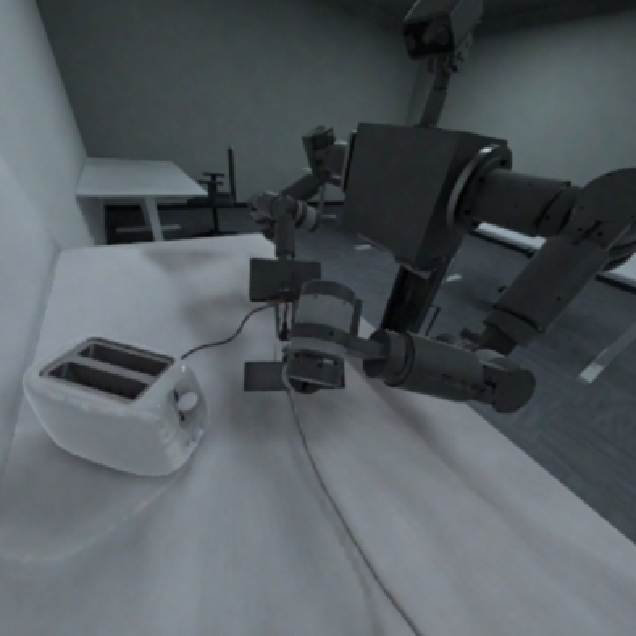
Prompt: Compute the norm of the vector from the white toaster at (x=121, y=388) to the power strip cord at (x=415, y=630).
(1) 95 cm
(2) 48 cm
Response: (2) 48 cm

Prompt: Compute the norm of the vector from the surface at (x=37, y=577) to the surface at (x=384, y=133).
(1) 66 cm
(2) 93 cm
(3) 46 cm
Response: (2) 93 cm

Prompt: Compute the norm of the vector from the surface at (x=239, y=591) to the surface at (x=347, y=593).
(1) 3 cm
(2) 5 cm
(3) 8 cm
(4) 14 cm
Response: (4) 14 cm

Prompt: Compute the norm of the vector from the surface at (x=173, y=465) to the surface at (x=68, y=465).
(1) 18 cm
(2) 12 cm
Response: (1) 18 cm

